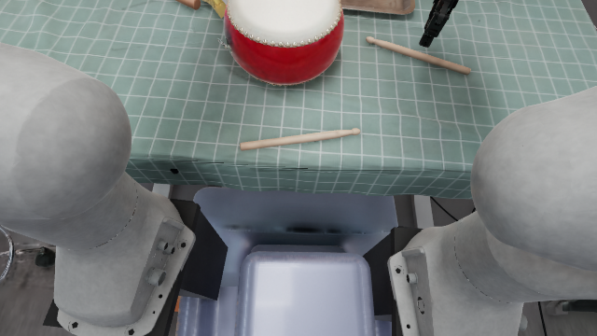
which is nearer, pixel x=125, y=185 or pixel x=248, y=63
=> Pixel x=125, y=185
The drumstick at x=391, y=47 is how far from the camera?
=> 72.0 centimeters
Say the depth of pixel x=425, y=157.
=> 60.9 centimeters
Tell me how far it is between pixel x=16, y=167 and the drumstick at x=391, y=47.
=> 71.1 centimeters
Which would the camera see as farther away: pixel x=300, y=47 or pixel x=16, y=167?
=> Pixel x=300, y=47
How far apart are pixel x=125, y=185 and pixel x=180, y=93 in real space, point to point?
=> 33.2 centimeters
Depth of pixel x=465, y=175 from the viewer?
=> 61.3 centimeters
